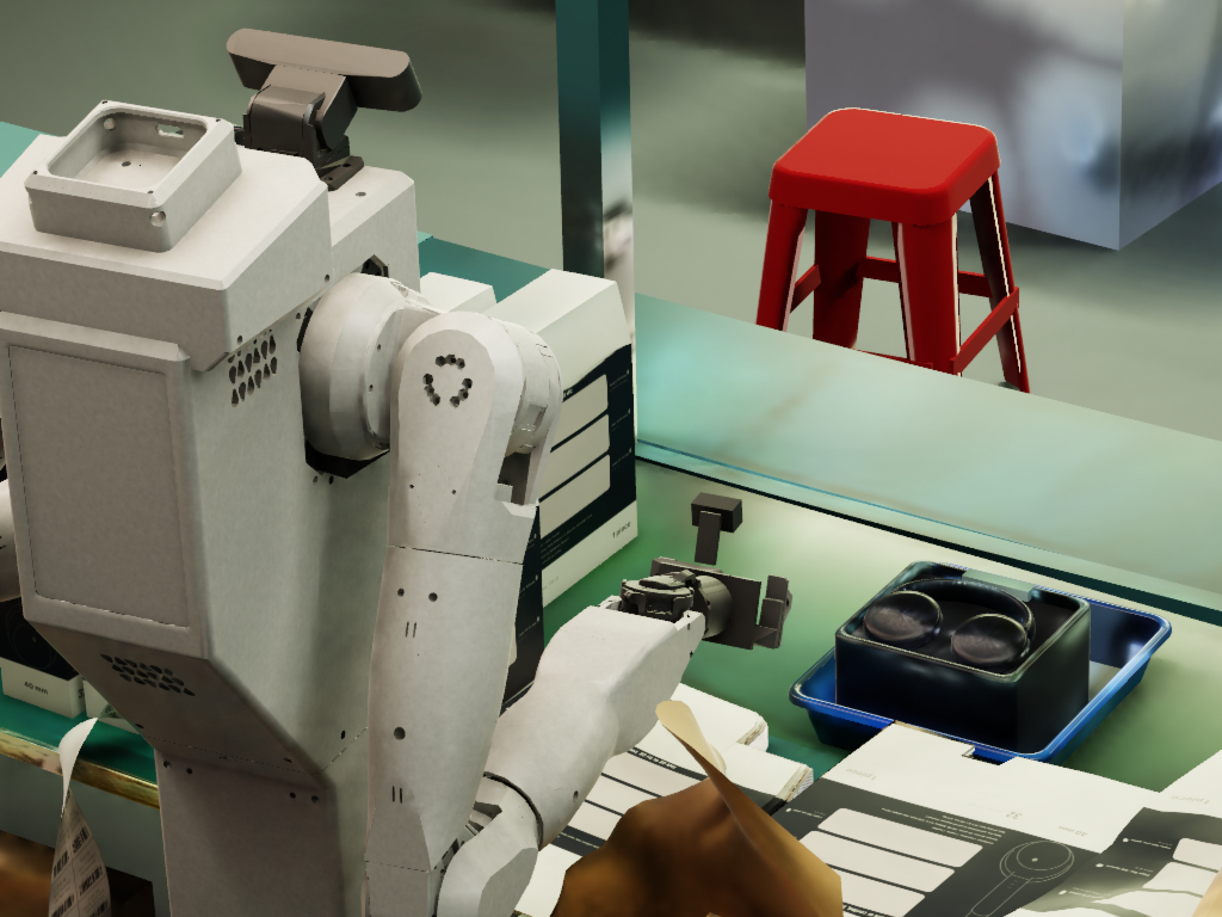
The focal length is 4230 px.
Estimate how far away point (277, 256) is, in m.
3.32
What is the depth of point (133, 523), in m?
3.40
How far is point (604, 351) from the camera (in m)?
4.51
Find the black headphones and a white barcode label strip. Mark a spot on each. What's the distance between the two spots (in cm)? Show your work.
Black headphones: pixel (909, 626), depth ≈ 418.3 cm
White barcode label strip: pixel (81, 875), depth ≈ 425.6 cm
Difference across the image ≈ 86.7 cm
Depth difference = 425.6 - 418.3 = 7.3 cm
Distance = √(difference across the image² + depth difference²) = √(86.7² + 7.3²) = 87.0 cm
